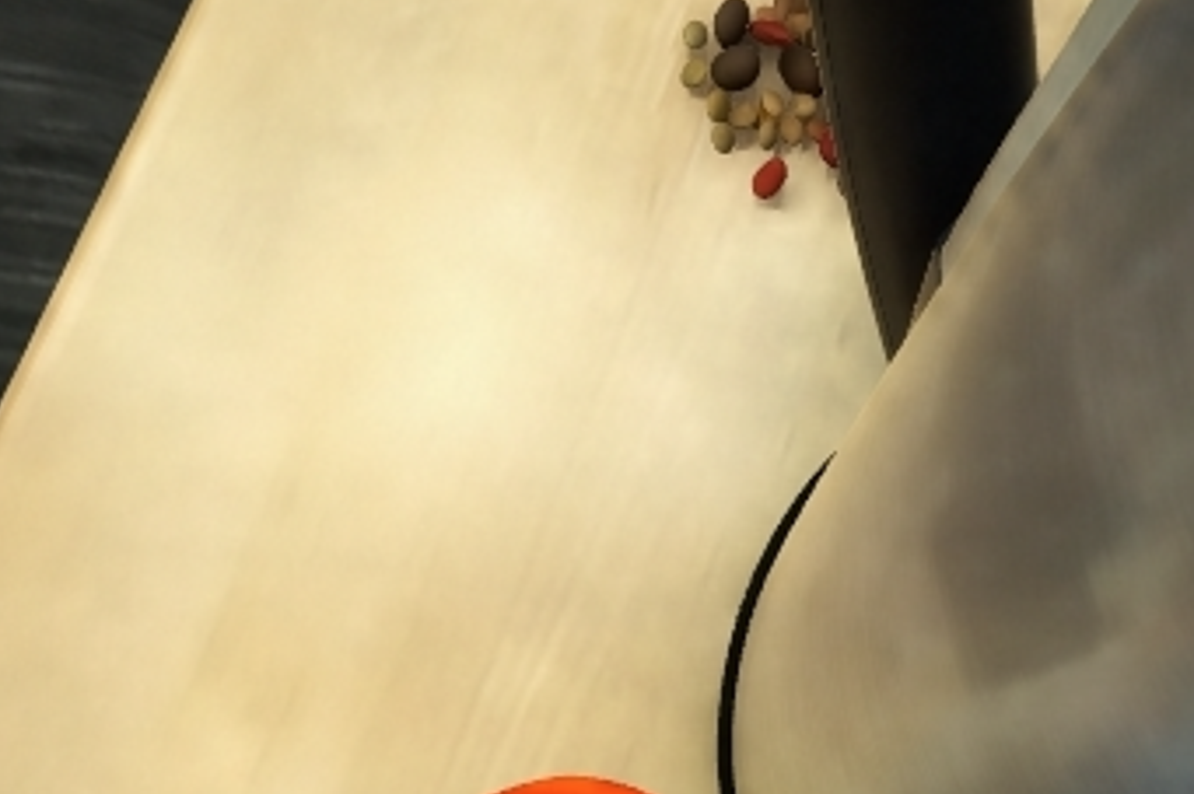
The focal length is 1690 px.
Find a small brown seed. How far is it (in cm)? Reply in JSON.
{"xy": [716, 110], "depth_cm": 31.4}
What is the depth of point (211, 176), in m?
0.31
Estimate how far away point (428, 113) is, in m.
0.32
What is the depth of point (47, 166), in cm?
138.7
